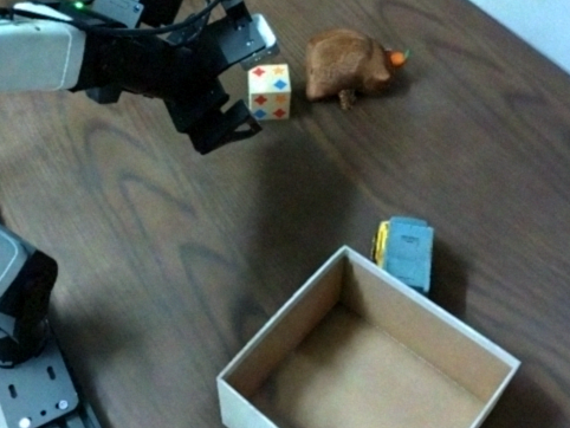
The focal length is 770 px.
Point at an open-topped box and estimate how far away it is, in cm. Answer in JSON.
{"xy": [342, 352], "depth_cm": 77.2}
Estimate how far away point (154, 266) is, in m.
0.857
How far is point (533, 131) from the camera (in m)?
0.938
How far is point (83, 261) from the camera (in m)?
0.868
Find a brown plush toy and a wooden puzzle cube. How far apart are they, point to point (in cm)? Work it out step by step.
Brown plush toy: pixel (331, 58), depth ~ 94.9 cm
Wooden puzzle cube: pixel (274, 105), depth ~ 96.4 cm
Offset in the image plane ~ 8.9 cm
Depth offset = 96.4 - 94.9 = 1.5 cm
Distance = sqrt(offset in the image plane**2 + depth offset**2) = sqrt(8.9**2 + 1.5**2) = 9.0 cm
